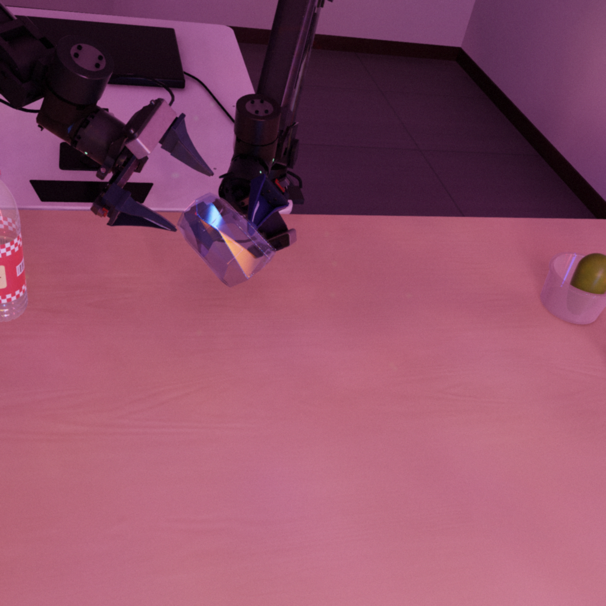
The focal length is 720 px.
| farthest of the clear tub at x=556, y=298 and the clear mug at x=202, y=230 | the clear tub |
| depth to pixel x=174, y=101 | 1474 millimetres |
| nearer of pixel x=19, y=145 and pixel x=264, y=316 | pixel x=264, y=316 |
| 3D dist pixel x=164, y=37 to the clear tub at x=556, y=298 | 1055 millimetres |
| Euclidean pixel x=510, y=436–the clear mug at x=202, y=230 | 477 millimetres |
| far object pixel x=208, y=489 vs pixel x=164, y=37 | pixel x=164, y=37 |
| pixel x=174, y=101 to pixel x=64, y=105 dist | 701 millimetres |
| pixel x=64, y=105 z-depth | 800 millimetres |
